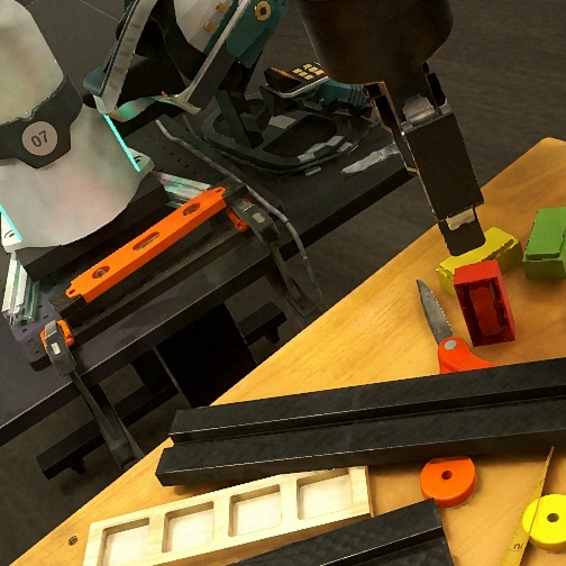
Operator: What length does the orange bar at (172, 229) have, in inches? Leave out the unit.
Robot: 8.9
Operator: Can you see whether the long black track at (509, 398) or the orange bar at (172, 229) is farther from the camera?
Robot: orange bar
